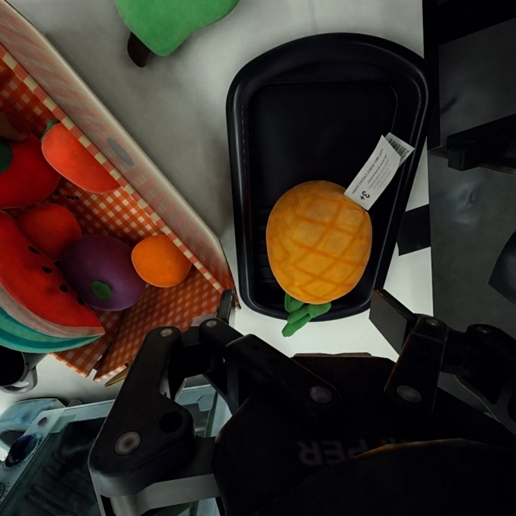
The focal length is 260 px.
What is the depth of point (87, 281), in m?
0.224
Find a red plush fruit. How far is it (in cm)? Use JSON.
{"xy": [42, 230], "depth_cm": 22.1}
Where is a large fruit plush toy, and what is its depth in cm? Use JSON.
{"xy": [329, 214], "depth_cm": 17.2}
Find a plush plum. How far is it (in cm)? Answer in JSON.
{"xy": [101, 281], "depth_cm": 22.6}
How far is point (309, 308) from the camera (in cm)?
24.1
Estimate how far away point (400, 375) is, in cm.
7.8
